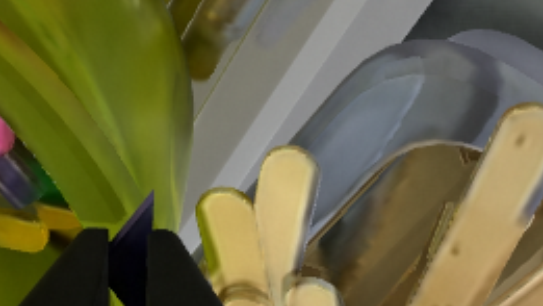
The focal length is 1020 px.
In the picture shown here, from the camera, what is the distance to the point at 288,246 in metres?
0.169

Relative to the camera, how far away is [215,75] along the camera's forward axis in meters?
0.210

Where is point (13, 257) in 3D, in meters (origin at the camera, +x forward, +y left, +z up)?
(0.228, 0.058, -0.024)

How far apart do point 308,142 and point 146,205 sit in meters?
0.062

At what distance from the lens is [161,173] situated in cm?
16.3

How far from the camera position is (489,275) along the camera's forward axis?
0.505ft

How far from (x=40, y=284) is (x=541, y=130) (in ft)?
0.248

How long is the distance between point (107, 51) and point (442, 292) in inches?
2.43

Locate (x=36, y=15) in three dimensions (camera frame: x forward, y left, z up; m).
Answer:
(0.145, 0.034, 0.020)

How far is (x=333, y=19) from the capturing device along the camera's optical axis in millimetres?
204

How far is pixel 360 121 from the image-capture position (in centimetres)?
16.2

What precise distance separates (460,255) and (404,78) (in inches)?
1.06

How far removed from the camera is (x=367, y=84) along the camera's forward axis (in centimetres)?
15.9

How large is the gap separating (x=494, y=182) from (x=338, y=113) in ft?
0.090

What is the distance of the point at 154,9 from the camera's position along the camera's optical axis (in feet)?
0.592

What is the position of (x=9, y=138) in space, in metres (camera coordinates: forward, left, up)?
(0.195, 0.051, 0.003)

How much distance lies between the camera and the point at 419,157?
0.168 m
